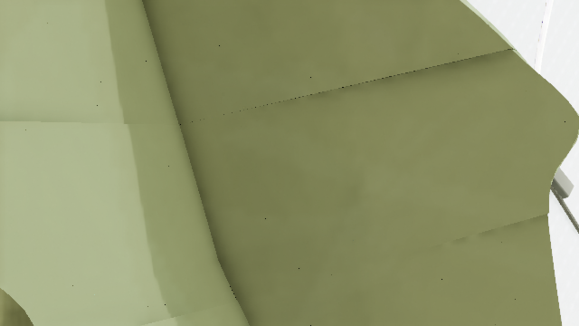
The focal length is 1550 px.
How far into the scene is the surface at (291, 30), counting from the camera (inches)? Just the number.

15.5

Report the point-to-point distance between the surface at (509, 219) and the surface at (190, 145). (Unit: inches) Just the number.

3.5

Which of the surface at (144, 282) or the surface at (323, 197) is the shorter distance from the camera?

surface at (144, 282)

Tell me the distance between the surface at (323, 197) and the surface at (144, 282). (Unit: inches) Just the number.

2.7

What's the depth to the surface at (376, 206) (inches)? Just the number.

15.5

